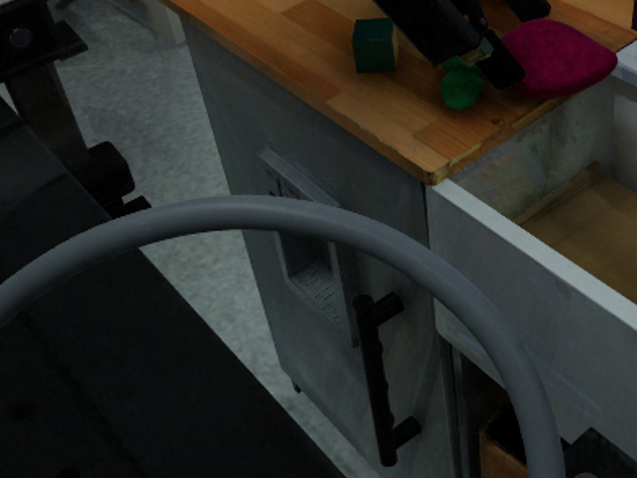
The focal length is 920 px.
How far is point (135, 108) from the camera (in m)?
1.64
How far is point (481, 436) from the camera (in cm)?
68.4
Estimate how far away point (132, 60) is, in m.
1.76
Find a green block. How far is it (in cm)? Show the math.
Position in the image: (382, 56)
Edges: (374, 18), (374, 73)
Apparent size = 73 - 18 = 55 px
True size: about 3.7 cm
Distance from the camera = focal length * true size / apparent size = 920 * 3.7 / 55 = 61.9 cm
